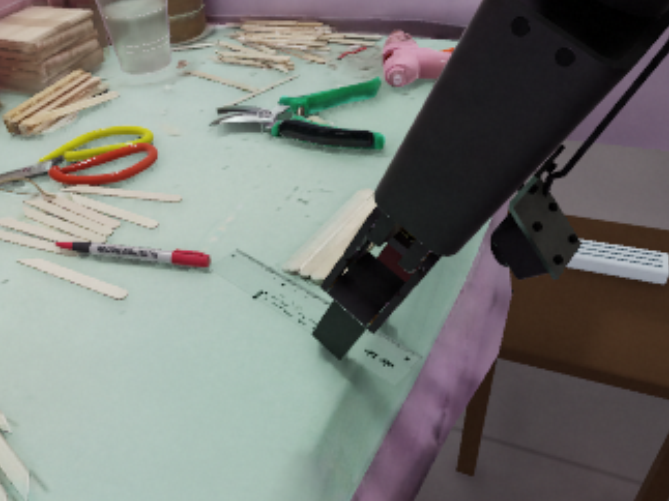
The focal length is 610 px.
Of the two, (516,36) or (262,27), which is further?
(262,27)

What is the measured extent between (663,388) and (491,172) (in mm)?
761

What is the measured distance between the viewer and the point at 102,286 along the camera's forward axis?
0.41 m

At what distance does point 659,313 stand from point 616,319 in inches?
2.46

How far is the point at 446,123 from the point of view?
204mm

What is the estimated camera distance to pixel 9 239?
0.46 metres

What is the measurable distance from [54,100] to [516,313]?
0.69 meters

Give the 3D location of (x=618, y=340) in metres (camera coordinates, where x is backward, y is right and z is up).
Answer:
(-0.895, 0.384, -0.124)

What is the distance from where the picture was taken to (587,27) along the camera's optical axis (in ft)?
0.58

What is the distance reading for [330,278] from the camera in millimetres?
282

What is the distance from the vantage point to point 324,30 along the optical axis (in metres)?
0.79

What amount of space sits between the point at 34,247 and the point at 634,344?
781 mm

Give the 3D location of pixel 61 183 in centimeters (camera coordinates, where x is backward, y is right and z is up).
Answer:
(-52.8, -24.6, 6.1)

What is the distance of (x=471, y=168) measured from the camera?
0.21 m

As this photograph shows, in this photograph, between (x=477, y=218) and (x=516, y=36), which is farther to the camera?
(x=477, y=218)

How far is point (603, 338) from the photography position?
89.8cm

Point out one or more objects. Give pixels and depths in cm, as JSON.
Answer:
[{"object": "marker pen", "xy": [79, 247], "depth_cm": 44.2}]

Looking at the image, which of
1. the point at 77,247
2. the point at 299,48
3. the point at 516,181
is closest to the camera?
the point at 516,181
